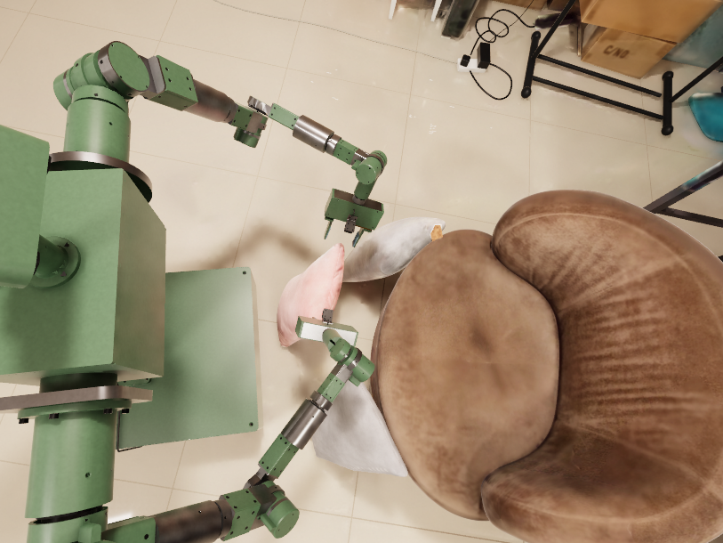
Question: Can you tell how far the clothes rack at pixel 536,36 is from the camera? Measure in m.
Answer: 2.16 metres

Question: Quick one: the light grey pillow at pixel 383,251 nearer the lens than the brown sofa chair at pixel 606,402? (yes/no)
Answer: no

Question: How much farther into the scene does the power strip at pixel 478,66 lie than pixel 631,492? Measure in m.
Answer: 1.16 metres

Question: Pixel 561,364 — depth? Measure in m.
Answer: 1.23 metres

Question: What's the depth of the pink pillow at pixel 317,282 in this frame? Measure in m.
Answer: 1.25 metres

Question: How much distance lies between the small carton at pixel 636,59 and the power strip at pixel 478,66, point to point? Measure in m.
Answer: 0.81 metres

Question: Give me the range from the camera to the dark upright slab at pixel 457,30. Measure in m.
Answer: 2.07 metres

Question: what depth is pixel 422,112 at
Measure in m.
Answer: 1.96 metres

